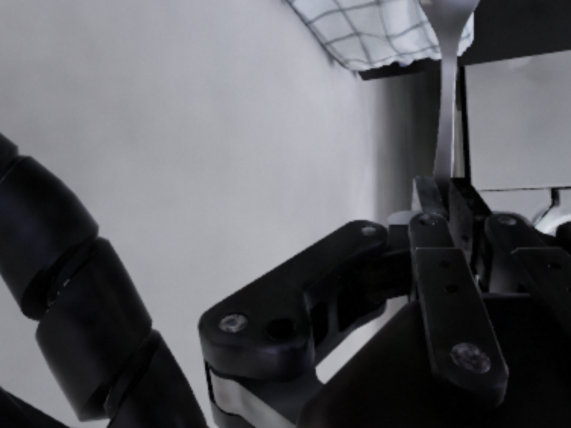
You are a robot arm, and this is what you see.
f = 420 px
Give the depth of point (328,25) relative to the camera. Answer: 389 mm
Depth to point (353,358), please. Answer: 80 mm
the depth at point (82,266)? Answer: 54 mm
Determine the distance from point (82,266) to point (444,91). Answer: 138 mm
What's the distance to point (444,91) from the camera position? Answer: 148 mm
Which one is more distant from the lens: point (466,355) or point (345,62)? Answer: point (345,62)
